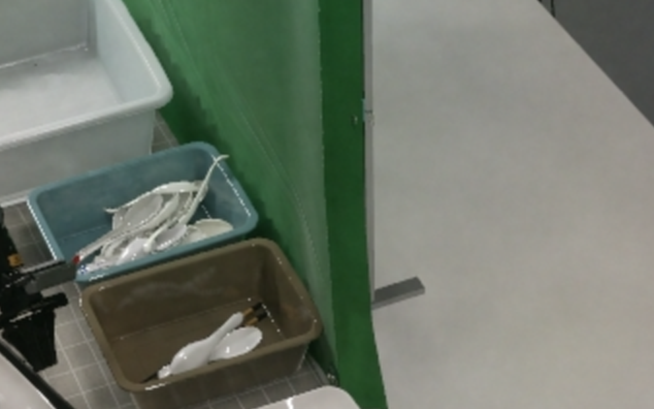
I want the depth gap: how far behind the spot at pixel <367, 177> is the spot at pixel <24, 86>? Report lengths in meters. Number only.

0.6

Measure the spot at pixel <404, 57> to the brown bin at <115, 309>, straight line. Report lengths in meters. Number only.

0.8

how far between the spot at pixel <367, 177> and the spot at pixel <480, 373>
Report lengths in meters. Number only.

0.3

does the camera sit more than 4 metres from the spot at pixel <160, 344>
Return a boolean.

false

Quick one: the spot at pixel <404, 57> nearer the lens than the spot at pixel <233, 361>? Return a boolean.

false

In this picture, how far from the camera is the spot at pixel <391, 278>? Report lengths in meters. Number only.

3.1

